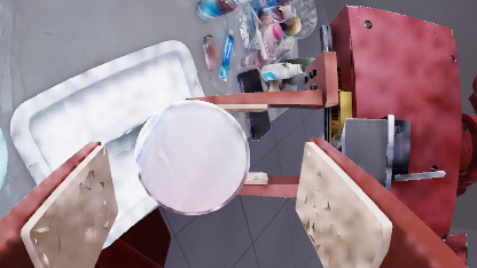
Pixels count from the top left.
<question>check: width of the white bottle at <179, 172> < 0.83 inches?
A) No B) Yes</question>
<answer>A</answer>
